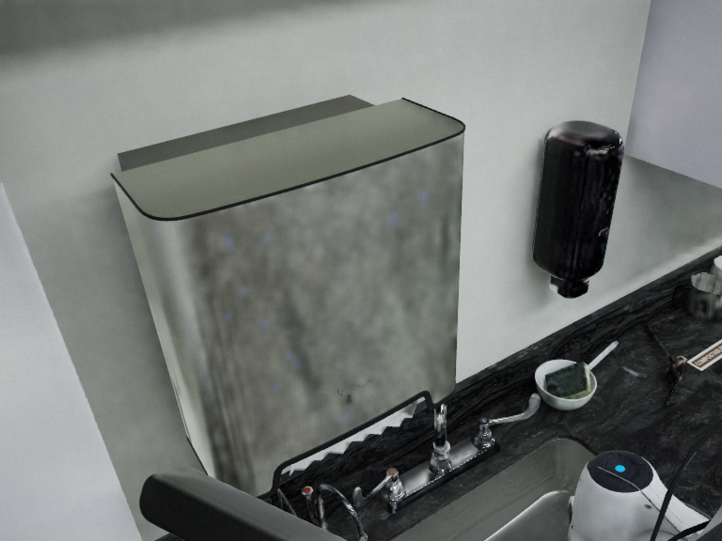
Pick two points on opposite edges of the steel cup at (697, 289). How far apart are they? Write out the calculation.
True size ≈ 10.5 cm
Edge pixels: (697, 273), (697, 318)
Size in pixels = 318 - 273 = 45 px
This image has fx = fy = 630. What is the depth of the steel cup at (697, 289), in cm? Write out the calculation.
Distance from the camera = focal length × true size / size in pixels = 630 × 10.5 / 45 = 147.0 cm
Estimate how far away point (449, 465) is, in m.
1.116
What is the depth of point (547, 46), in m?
0.924
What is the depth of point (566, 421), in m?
1.216
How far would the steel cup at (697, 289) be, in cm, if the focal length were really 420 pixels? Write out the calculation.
Distance from the camera = focal length × true size / size in pixels = 420 × 10.5 / 45 = 98.0 cm
